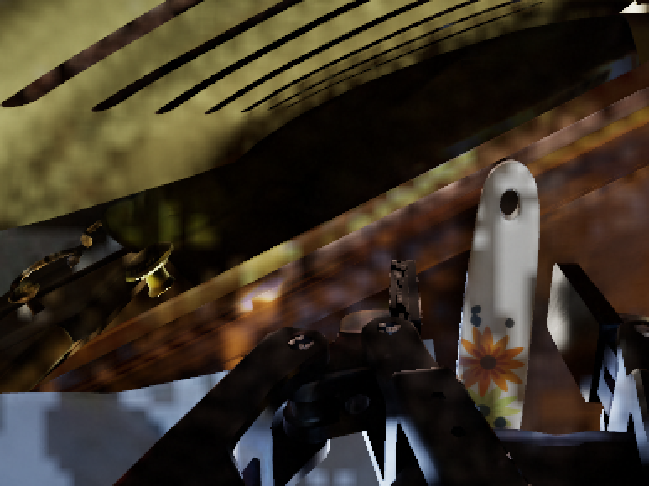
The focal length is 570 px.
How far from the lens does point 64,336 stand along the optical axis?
0.412 metres

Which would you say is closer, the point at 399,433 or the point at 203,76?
the point at 399,433

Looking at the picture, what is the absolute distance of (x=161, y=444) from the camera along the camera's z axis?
9.3cm

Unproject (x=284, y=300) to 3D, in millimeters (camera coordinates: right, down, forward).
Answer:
(-12, 18, 188)

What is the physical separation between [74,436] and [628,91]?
0.871 feet

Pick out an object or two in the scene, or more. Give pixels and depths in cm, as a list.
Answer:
- spatula (482, 351): 17.3 cm

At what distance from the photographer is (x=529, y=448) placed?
0.092m

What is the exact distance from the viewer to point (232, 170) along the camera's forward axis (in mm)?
497

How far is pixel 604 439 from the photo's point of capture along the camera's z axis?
93 millimetres

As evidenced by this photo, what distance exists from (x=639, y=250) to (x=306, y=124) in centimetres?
35.3

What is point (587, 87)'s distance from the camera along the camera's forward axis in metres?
0.433

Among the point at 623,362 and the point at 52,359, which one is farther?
the point at 52,359

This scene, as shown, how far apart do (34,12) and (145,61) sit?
5.7cm

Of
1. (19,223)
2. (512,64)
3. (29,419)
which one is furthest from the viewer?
(512,64)

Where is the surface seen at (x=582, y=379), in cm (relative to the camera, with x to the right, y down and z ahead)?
(6.4, 3.4, 13.7)

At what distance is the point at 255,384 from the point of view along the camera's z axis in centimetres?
10.6

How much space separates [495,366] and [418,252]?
0.043 metres

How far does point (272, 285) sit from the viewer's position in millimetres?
193
